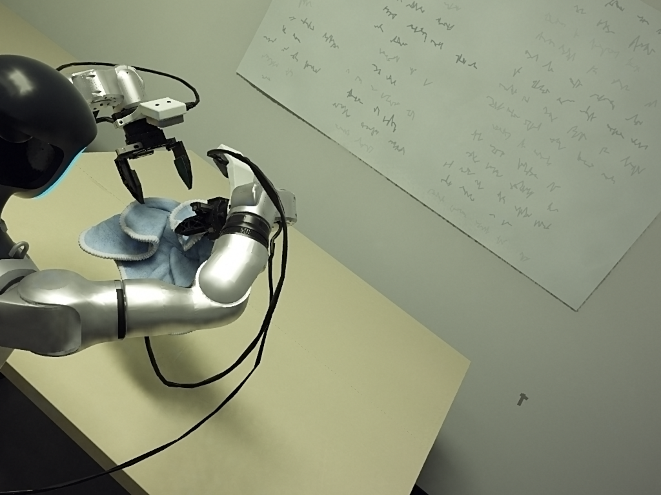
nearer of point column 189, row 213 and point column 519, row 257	point column 189, row 213
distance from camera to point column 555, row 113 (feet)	6.6
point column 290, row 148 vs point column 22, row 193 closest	point column 22, row 193
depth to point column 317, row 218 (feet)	7.8
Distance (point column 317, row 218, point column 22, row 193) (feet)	5.7
